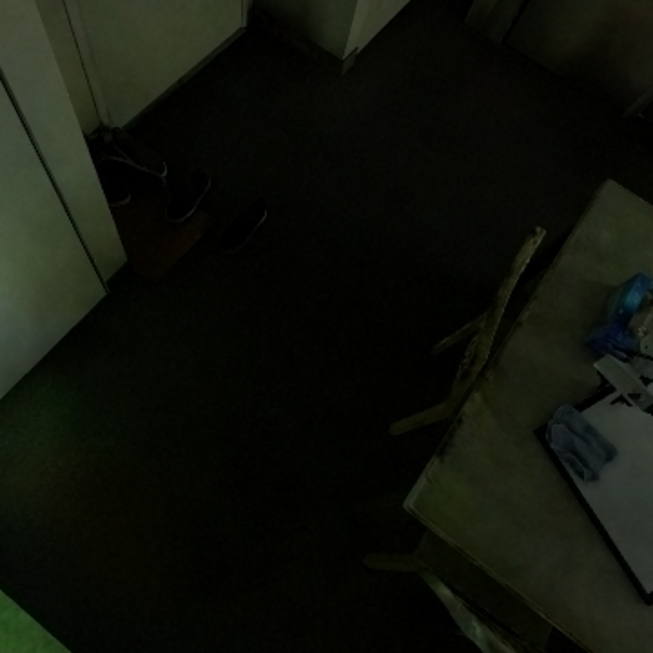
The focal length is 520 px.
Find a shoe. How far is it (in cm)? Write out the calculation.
Location: (126, 175)
Edges: (99, 162), (162, 188)
Size in the image = sqrt((162 - 99)^2 + (188 - 162)^2) = 68 px
True size: about 28.6 cm
Distance from the camera = focal length * true size / size in the image = 520 * 28.6 / 68 = 218.7 cm
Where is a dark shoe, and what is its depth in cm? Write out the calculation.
Location: (149, 160)
Edges: (112, 136), (166, 170)
Size in the image = sqrt((166 - 112)^2 + (170 - 136)^2) = 64 px
True size: about 27.5 cm
Distance from the camera = focal length * true size / size in the image = 520 * 27.5 / 64 = 223.4 cm
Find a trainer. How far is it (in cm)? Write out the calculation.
Location: (234, 240)
Edges: (221, 251), (266, 205)
Size in the image = sqrt((266 - 221)^2 + (251 - 205)^2) = 64 px
True size: about 27.9 cm
Distance from the camera = focal length * true size / size in the image = 520 * 27.9 / 64 = 226.7 cm
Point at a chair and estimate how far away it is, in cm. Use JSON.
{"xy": [487, 327], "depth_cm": 122.0}
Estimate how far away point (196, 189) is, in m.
2.201
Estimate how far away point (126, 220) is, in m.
2.197
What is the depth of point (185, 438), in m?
1.910
